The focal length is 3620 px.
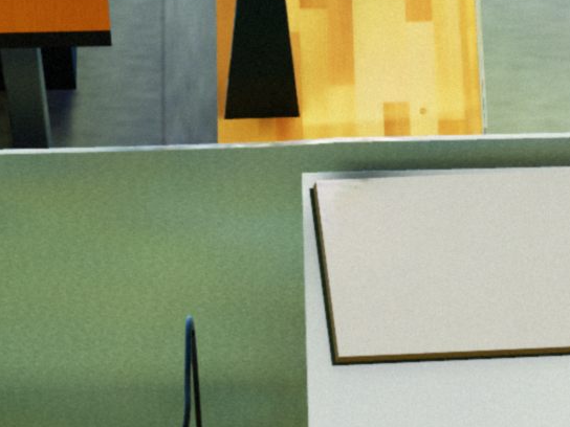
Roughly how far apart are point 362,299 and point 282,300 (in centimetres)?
42.0

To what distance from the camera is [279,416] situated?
168.61 inches

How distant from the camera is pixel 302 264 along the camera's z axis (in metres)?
4.053

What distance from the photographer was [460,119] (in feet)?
13.170

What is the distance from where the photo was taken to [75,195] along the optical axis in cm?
391.0

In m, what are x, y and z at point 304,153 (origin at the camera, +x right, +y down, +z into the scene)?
(0.020, -0.063, 3.816)

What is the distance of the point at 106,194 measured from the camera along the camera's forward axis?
12.827 feet

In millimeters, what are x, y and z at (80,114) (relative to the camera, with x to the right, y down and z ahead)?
(-263, -127, 4663)

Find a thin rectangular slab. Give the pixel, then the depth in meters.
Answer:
[526, 245], 3.724 meters

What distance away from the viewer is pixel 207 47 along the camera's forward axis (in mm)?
4713

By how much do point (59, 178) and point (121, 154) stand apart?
0.099 meters

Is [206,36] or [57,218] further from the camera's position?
[206,36]

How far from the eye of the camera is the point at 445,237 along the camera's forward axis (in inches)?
146.86

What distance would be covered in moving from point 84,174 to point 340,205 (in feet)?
0.961

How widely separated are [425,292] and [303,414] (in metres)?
0.619

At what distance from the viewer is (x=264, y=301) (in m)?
4.106

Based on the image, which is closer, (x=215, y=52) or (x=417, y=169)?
(x=417, y=169)
